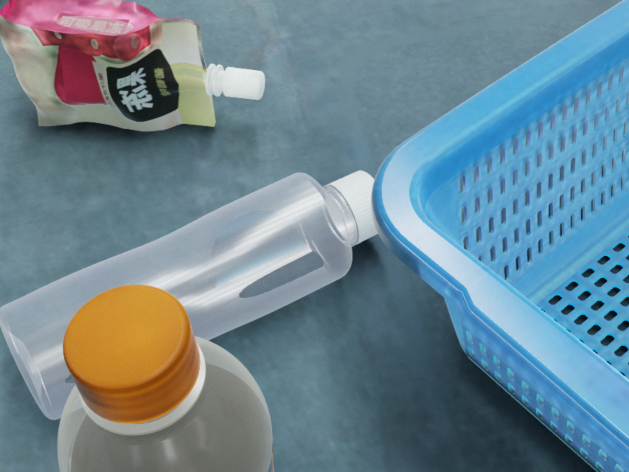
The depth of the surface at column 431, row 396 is 0.353 metres.
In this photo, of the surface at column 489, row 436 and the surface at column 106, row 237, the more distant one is the surface at column 106, row 237.
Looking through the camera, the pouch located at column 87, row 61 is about 0.420 metres away.
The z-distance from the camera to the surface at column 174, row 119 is 0.466 metres.
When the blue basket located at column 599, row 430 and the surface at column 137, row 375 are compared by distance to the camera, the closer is the surface at column 137, row 375.
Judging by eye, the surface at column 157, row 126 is 0.465 metres from the camera.
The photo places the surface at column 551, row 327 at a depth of 0.251 metres.
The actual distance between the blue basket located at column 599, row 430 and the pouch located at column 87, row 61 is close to 0.310 metres.
